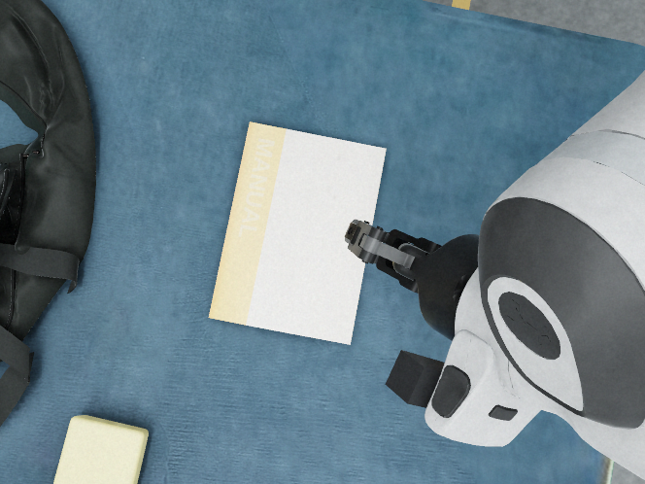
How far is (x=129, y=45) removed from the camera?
2.034ft

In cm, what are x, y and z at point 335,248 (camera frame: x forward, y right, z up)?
(59.0, 1.4, -0.7)

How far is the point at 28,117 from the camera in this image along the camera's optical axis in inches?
23.68

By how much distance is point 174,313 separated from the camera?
0.588 metres

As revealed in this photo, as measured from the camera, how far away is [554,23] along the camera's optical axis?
1.426 meters

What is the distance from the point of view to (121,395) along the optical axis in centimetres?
57.8

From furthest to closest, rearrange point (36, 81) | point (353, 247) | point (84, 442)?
1. point (36, 81)
2. point (84, 442)
3. point (353, 247)

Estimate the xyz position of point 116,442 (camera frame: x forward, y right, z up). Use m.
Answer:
(0.547, -0.196, -0.191)

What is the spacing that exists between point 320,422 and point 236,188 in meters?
0.254

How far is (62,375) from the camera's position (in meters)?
0.580

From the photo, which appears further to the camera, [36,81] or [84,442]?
[36,81]

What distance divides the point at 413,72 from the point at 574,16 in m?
1.045

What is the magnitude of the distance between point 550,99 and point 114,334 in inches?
20.54

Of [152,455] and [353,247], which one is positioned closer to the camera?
[353,247]

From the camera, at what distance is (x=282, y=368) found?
581mm

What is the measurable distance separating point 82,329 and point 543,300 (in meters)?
0.502

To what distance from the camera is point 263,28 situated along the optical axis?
623mm
